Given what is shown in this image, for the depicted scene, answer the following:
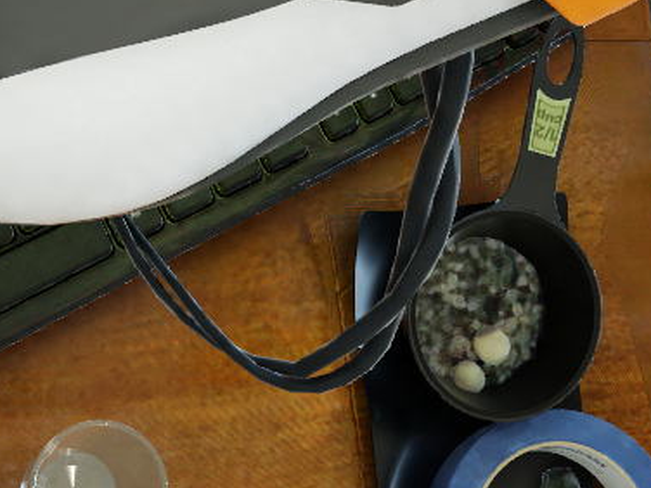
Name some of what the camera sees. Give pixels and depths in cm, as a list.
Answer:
- blue tape roll (490, 447): 61.2 cm

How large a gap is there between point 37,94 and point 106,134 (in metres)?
0.014

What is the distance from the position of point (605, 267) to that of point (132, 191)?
46.3 centimetres

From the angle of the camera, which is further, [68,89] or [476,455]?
[476,455]

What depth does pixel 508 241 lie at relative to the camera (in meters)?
0.636

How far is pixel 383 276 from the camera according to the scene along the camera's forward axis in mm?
633

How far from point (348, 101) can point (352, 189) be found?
1.301 ft

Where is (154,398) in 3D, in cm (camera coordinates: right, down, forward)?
(-6.9, 6.3, 59.9)

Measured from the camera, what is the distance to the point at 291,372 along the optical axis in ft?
1.209

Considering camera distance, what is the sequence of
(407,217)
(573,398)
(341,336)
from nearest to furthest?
(407,217) < (341,336) < (573,398)

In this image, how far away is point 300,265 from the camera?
0.633 metres

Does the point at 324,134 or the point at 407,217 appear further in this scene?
the point at 324,134

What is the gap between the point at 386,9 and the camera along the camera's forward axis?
0.227 m

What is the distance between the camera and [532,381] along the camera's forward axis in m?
0.629

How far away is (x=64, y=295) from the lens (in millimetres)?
582

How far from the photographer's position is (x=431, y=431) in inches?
24.83

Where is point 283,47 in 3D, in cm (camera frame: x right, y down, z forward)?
(-0.7, -3.1, 23.0)

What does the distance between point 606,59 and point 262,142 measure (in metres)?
0.476
